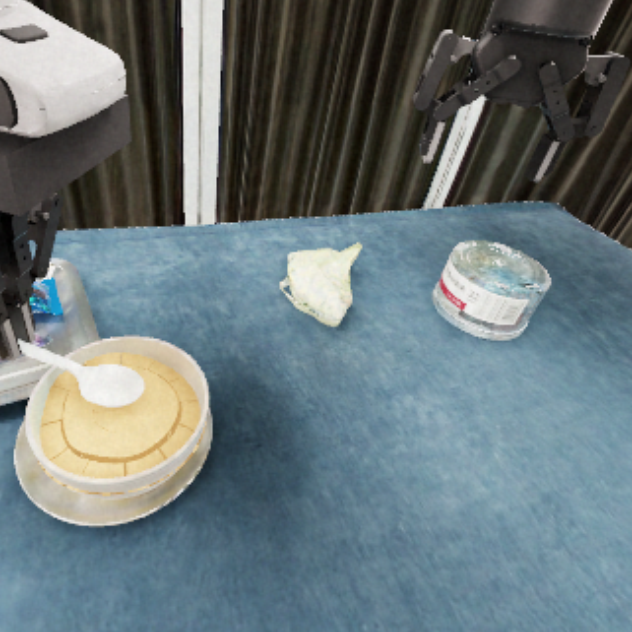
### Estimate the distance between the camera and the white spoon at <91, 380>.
11.4 inches

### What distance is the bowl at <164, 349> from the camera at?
12.9 inches

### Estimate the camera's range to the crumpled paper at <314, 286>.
18.4 inches

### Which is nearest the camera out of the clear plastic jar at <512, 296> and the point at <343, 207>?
The clear plastic jar at <512, 296>

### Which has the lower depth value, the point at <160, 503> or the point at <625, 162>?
The point at <160, 503>

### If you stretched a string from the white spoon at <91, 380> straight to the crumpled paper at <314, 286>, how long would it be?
9.6 inches

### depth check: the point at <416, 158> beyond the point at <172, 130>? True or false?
True

